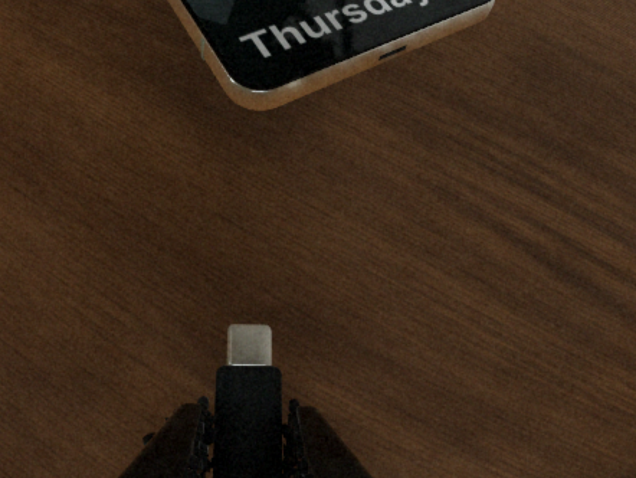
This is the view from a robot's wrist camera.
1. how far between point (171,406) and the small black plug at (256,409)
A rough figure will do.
6 cm
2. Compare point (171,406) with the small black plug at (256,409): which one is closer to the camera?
The small black plug at (256,409)
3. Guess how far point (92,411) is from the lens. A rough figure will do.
14 cm
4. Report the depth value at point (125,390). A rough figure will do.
15 cm
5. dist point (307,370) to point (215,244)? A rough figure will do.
4 cm
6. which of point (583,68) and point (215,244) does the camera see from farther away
Point (583,68)
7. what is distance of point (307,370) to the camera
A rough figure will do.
15 cm
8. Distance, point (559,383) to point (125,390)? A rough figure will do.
11 cm
